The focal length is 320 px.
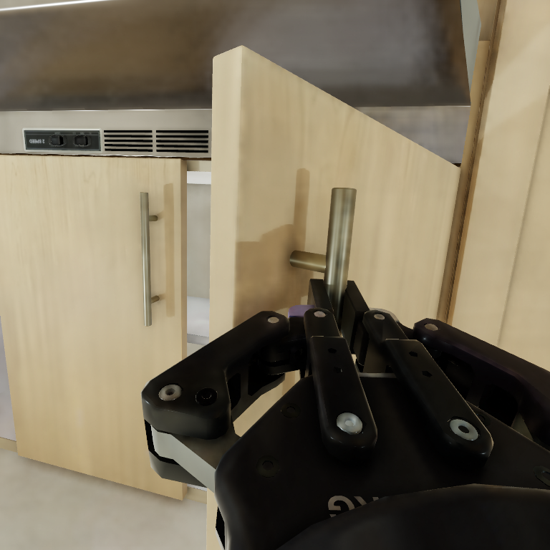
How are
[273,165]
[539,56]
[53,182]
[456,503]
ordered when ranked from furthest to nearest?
[53,182], [539,56], [273,165], [456,503]

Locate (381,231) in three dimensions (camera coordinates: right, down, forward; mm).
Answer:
(84, -34, 253)

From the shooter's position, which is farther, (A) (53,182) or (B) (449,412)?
(A) (53,182)

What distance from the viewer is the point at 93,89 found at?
1.427ft

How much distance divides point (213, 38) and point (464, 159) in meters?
0.324

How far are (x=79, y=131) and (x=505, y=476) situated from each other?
2.008ft

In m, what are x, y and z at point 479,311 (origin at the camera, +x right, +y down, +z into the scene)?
(0.262, 0.047, 0.409)

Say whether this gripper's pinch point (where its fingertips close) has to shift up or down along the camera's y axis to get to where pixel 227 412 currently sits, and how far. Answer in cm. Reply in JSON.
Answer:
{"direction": "down", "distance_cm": 2.3}

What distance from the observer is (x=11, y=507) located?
58.0 centimetres

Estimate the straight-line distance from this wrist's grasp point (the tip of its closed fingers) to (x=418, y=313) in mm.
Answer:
247

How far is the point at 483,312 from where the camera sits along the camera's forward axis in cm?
40.8

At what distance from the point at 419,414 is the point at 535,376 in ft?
0.150

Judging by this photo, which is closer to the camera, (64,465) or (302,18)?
(302,18)

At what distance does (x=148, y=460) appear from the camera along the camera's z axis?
1.927 feet

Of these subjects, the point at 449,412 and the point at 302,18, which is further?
the point at 302,18

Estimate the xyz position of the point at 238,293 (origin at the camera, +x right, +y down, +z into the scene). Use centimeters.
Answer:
(-1.7, 0.9, 14.6)

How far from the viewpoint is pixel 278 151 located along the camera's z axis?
0.149m

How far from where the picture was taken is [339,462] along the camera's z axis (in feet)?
0.230

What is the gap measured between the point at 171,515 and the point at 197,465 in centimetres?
65.7

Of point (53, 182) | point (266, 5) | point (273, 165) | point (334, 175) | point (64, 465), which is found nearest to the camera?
point (273, 165)

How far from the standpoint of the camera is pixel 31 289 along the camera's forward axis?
575mm

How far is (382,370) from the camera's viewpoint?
0.344 ft

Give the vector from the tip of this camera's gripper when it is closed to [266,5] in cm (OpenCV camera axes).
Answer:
(-3.7, -25.4, 11.6)

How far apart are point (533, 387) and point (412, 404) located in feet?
0.128

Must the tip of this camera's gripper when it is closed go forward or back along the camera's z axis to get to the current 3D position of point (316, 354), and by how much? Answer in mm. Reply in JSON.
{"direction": "back", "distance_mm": 77}

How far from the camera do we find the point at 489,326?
0.410 metres
